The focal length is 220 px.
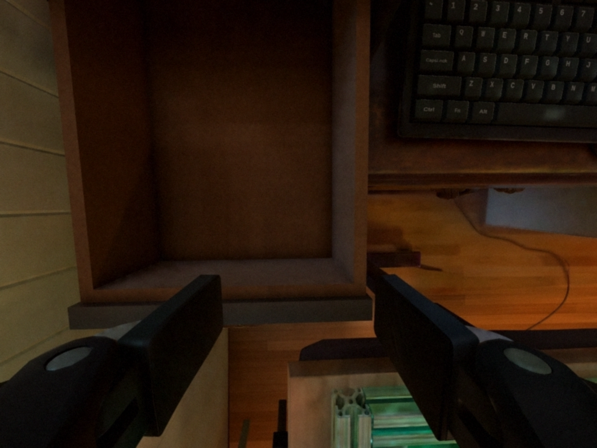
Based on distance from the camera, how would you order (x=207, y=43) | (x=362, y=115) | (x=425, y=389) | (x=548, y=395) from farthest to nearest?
(x=207, y=43), (x=362, y=115), (x=425, y=389), (x=548, y=395)

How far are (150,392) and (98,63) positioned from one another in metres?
0.192

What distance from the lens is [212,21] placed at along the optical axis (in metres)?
0.184

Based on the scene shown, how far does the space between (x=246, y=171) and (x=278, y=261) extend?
86mm

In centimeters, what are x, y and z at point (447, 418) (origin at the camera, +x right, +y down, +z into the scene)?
(2.9, 3.8, 4.3)

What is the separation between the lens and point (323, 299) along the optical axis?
5.25 inches

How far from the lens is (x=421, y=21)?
0.596 ft

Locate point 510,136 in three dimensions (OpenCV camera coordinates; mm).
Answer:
(198, -82, 203)

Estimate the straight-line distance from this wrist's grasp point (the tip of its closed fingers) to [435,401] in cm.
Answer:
4.9

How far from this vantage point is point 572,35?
0.613 ft

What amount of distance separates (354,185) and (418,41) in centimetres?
15.8

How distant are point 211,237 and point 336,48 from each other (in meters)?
0.191

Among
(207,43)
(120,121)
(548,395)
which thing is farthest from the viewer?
(207,43)

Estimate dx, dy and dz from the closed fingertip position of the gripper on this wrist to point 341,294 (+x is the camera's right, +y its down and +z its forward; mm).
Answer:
(27, 17, 54)

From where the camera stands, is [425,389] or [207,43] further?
[207,43]

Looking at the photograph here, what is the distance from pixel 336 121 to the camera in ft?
0.582

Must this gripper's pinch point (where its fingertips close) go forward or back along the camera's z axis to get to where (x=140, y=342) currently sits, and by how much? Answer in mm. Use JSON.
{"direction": "back", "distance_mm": 42}

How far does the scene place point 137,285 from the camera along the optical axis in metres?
0.138

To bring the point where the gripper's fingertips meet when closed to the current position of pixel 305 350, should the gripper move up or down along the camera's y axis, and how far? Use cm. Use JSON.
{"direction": "down", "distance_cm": 15.8}

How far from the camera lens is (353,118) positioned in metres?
0.132

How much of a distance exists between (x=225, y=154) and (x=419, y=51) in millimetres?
189

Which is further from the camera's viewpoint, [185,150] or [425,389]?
[185,150]

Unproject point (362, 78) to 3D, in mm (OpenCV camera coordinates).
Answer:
(37, -85, 127)

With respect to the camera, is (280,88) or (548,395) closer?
(548,395)

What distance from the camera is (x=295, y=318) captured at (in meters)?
0.132

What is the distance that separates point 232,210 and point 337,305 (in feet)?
0.407

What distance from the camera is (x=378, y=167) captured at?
21.7cm
